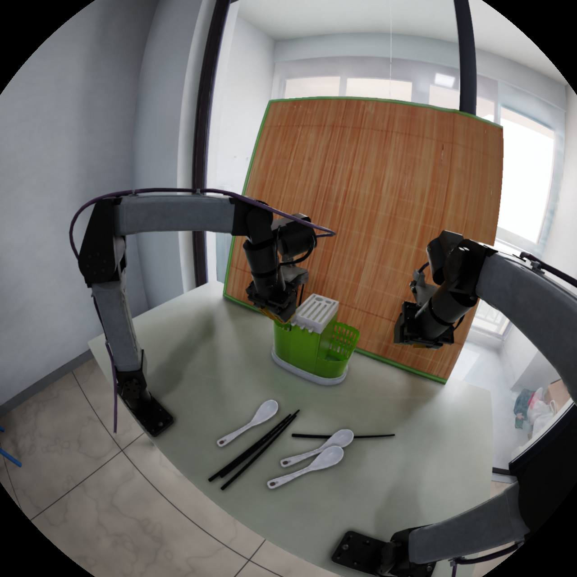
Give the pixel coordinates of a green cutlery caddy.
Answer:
(296, 354)

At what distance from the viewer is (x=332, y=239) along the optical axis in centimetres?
71.0

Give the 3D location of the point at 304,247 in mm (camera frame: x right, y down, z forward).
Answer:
(28, -73, 421)

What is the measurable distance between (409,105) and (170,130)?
1.074 metres

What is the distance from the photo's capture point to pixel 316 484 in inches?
13.82

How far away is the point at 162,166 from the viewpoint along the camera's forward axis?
3.397 ft

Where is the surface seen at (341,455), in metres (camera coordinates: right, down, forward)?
(0.106, 0.332, 0.386)

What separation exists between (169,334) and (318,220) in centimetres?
60.4

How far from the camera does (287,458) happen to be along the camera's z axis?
0.394 m

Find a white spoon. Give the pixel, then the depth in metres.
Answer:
(329, 454), 0.402 metres

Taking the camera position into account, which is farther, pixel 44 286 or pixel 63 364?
pixel 63 364

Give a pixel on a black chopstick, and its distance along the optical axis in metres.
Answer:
(244, 469), 0.367 metres

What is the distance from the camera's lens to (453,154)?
496mm

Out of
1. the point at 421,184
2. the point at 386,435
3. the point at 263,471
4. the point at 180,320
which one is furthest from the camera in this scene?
the point at 180,320

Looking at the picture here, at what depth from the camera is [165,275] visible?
1358mm

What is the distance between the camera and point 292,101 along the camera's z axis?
27.61 inches

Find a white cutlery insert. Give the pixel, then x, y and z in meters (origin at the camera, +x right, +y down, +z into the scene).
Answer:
(310,314), at (0.051, 0.061, 0.550)

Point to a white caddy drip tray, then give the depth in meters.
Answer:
(309,377), 0.597 meters

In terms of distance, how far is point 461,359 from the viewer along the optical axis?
1.664m

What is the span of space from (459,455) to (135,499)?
124.8 cm

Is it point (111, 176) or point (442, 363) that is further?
point (111, 176)

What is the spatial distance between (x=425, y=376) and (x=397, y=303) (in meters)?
0.244
